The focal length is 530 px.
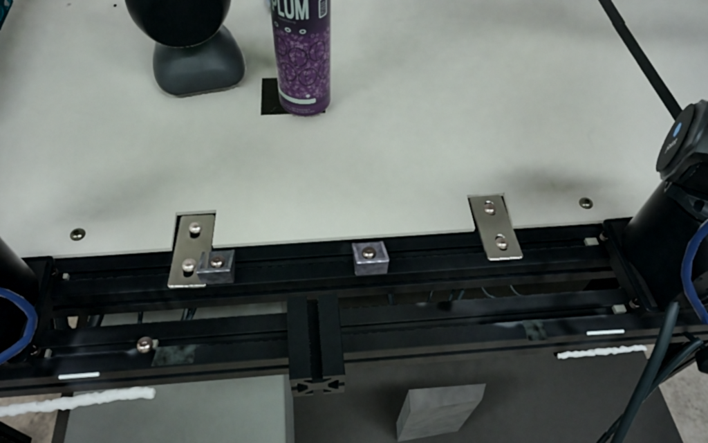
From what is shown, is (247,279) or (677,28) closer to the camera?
(247,279)

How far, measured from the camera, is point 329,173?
0.532m

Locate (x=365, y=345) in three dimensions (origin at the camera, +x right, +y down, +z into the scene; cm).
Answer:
(0.9, 10.1, 43.5)

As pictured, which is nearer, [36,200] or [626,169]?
[36,200]

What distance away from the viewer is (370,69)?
2.054 feet

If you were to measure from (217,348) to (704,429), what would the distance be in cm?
122.5

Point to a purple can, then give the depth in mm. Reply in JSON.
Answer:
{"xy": [313, 46], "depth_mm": 501}

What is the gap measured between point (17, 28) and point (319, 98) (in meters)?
0.397

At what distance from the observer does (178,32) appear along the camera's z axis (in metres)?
0.520

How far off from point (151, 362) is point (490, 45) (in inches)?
20.66

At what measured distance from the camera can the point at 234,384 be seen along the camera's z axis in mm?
617

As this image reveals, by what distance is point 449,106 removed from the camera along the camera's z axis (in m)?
0.595

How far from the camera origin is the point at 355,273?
0.471 metres

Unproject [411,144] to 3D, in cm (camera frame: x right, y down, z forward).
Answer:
(6.1, -8.1, 55.9)

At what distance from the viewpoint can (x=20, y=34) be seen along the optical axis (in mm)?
639

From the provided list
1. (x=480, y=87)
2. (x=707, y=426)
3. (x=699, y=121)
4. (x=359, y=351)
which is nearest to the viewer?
(x=699, y=121)

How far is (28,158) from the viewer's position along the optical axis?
53.0cm

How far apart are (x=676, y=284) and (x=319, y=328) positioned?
281 mm
